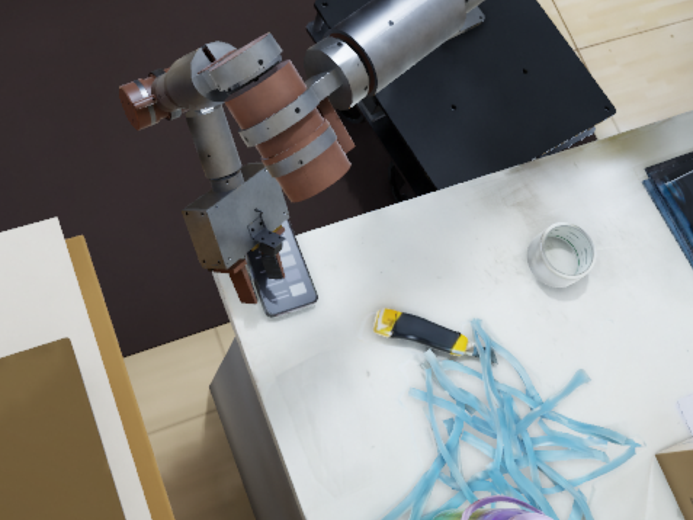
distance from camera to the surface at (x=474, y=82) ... 183 centimeters
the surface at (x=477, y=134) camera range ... 179 centimeters
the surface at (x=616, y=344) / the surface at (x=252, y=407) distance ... 59 centimeters
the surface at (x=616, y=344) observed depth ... 134 centimeters
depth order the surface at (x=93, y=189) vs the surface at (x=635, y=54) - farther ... the surface at (x=635, y=54)
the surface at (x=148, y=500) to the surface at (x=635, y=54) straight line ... 203 centimeters
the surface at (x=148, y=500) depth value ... 86 centimeters
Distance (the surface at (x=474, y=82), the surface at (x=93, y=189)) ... 88 centimeters
